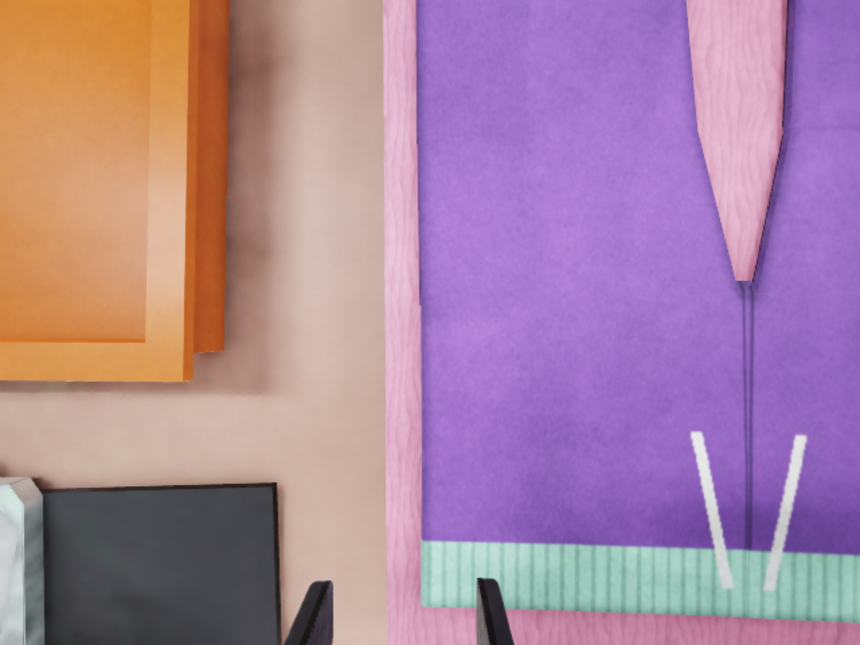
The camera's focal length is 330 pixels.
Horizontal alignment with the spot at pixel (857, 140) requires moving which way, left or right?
Right
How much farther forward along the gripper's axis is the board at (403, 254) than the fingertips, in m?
0.064 m
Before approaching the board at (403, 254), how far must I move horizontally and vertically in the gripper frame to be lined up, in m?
Left 0.005 m, then up 0.121 m
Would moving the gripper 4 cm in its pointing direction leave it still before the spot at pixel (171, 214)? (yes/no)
Yes
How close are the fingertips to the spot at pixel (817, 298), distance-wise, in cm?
22.1 cm
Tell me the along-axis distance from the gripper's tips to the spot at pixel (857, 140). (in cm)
5.6 cm
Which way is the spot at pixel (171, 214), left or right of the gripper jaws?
Left
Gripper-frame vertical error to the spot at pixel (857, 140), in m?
Up 0.174 m
